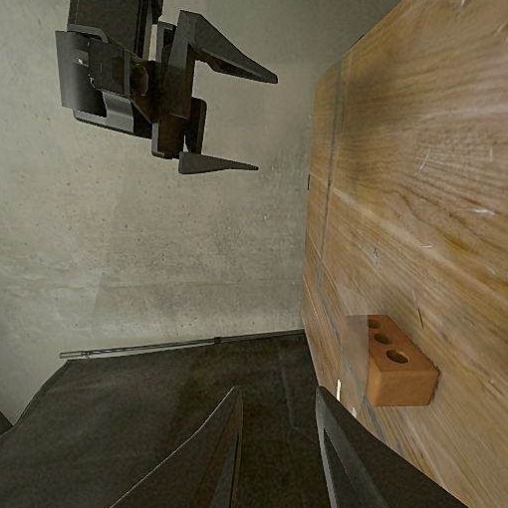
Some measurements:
Question: How far away is the orange brown block seen at 402,367 from the hand's fingertips? Roughly is fine. Reply in plain English.
Answer: It measures 7 inches.

Question: How far away is the point at 217,67 from the hand's fingertips? Roughly is fine. Reply in plain English.
Answer: It measures 12 inches.

Question: How far away is the point at 448,55 from the hand's fingertips? Roughly is fine. Reply in plain English.
Answer: It measures 11 inches.

Question: How far away is the point at 447,279 from the hand's fingertips? Roughly is fine. Reply in plain English.
Answer: It measures 7 inches.

